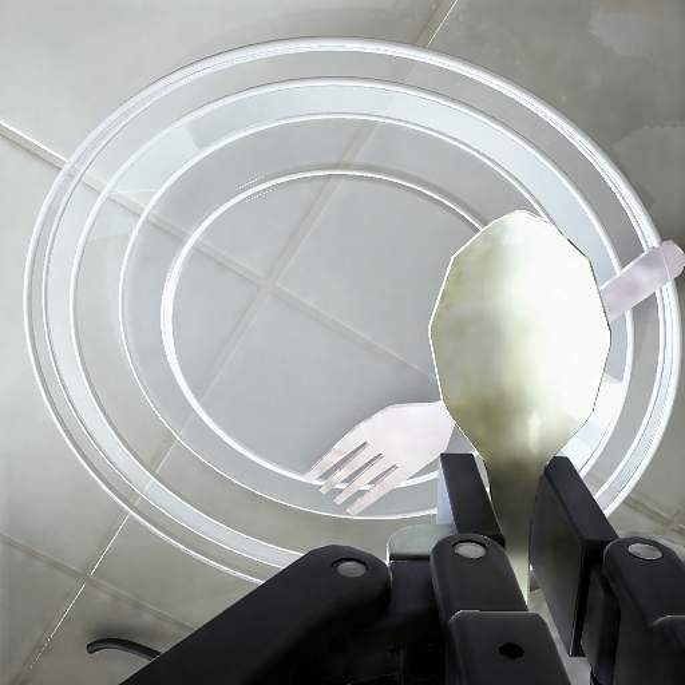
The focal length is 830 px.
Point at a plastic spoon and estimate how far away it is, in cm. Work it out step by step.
Position in the image: (538, 373)
Endpoints: (437, 381), (581, 427)
Apparent span = sqrt((581 - 437)**2 + (427 - 381)**2) = 151 px
Physical span ~ 2.7 cm
Distance = focal length * physical span / apparent span = 830 * 2.7 / 151 = 14.8 cm
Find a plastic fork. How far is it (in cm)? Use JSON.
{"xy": [418, 442], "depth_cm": 25.7}
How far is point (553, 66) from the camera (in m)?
0.20
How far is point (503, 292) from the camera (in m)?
0.15
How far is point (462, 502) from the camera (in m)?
0.14
